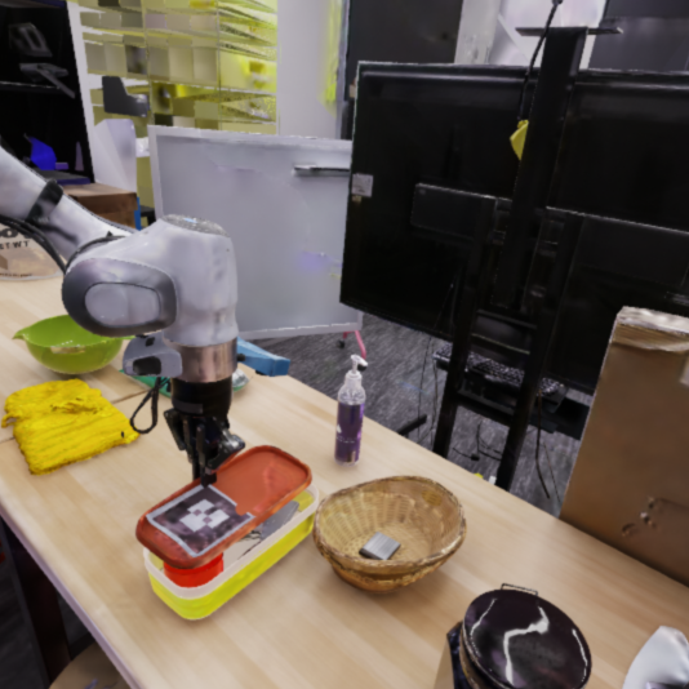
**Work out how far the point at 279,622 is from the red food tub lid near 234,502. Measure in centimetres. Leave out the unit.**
15.9

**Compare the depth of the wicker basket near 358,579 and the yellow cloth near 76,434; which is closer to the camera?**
wicker basket

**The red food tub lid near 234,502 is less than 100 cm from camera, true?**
Yep

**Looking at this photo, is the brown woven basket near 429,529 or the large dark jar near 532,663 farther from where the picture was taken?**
brown woven basket

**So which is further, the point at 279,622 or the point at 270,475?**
point at 270,475

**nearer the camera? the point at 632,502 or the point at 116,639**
point at 116,639

